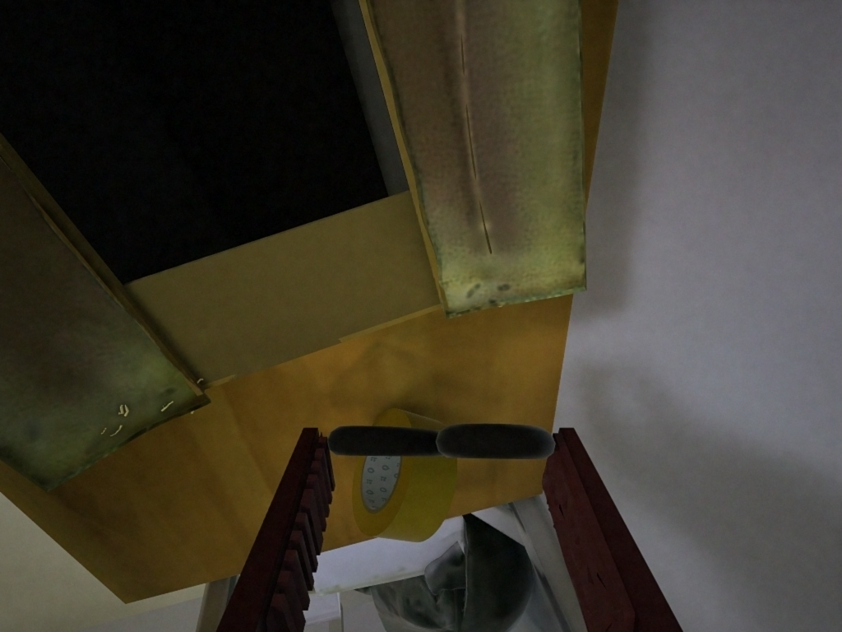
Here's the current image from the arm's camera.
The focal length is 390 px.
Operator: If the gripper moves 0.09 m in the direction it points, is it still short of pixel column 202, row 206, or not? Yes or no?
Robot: Yes
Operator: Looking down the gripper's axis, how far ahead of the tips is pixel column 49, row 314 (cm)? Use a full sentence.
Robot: The approach-axis offset between the TCP and pixel column 49, row 314 is 5.4 cm.
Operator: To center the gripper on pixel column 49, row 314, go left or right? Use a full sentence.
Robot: From the hand's current position, pixel column 49, row 314 is to the left.
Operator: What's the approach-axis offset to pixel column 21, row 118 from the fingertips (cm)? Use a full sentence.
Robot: Projected onto the approach axis, the distance from the fingertips to pixel column 21, row 118 comes to 7.9 cm.
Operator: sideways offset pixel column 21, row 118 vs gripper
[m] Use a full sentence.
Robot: The lateral shift required before the jaws line up with pixel column 21, row 118 is 0.147 m to the left.
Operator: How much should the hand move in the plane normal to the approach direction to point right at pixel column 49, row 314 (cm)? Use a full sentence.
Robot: The alignment correction needed for pixel column 49, row 314 in the end effector's frame is 14.7 cm to the left and 1.6 cm up.
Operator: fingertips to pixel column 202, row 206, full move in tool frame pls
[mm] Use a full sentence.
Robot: Using the gripper's own axes, the move from the fingertips to pixel column 202, row 206 is 155 mm to the left, 22 mm up and 195 mm forward.
